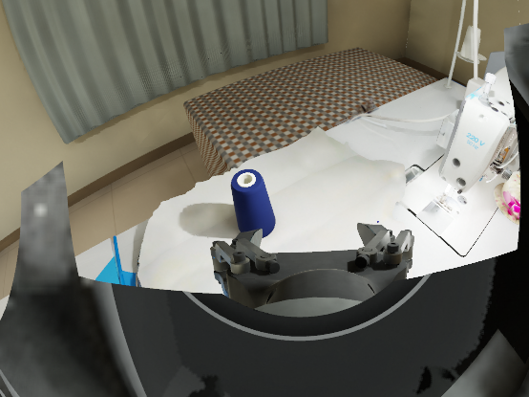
Would the gripper have to move left or right to meet the sewing machine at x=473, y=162?
Answer:
Right.
Up or down in my own frame, to aim at the sewing machine?
Answer:
Up.
How far sideways must you move the gripper to be aligned with the navy thread cone at x=246, y=201? Use centimetres.
Answer:
Left by 7.6 cm.
Which way and how far, horizontally and vertically, to line the fingers up with the spot at pixel x=460, y=235? Use centimetres.
Answer:
Right by 28.6 cm; down by 7.2 cm.
In this image, is the spot at pixel x=485, y=205 less than 20 cm from the tips of the fingers?
Answer:
No.
Please say distance from gripper finger tip until the spot at pixel x=413, y=200. Use centimetres.
Answer:
Approx. 31.2 cm.
Find how much the navy thread cone at x=246, y=201 is above or below the end effector axis, per the wrist camera. Use centimetres.
Answer:
Up by 0.8 cm.
